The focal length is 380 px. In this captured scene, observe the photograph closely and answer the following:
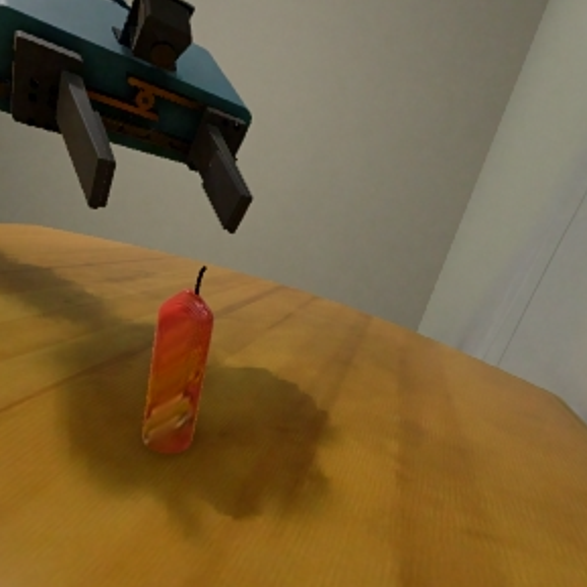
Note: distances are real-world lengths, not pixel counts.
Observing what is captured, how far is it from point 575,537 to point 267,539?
17.5 centimetres

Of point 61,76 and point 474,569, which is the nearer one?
point 474,569

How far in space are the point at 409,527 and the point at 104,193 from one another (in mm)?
207

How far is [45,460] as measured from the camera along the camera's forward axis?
0.151m

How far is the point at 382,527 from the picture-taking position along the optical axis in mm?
168

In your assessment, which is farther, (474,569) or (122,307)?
(122,307)

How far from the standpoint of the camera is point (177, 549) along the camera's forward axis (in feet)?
0.416

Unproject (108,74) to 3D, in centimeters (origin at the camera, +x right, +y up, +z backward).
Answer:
(-9.9, 11.1, -21.5)

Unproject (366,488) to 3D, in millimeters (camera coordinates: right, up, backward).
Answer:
(37, -106, -193)

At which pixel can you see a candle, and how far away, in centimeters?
[187, 309], 16.5 centimeters

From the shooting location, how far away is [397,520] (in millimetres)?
175

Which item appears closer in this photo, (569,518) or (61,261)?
(569,518)

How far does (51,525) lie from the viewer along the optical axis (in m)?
0.122

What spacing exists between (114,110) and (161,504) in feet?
0.693

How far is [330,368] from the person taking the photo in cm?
35.0

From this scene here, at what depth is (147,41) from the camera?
20.3cm

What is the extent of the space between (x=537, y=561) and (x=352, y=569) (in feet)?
0.327

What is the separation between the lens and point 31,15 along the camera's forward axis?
186 millimetres
